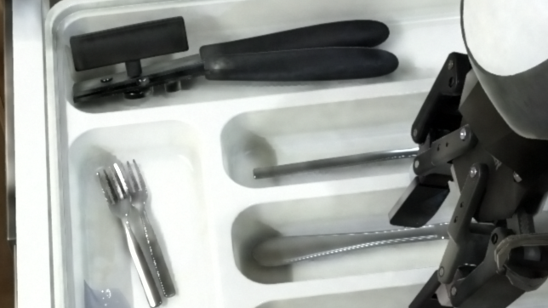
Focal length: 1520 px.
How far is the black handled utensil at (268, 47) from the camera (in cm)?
97.0
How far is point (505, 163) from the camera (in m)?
0.732
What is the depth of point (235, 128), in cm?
92.8
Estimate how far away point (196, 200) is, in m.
0.926
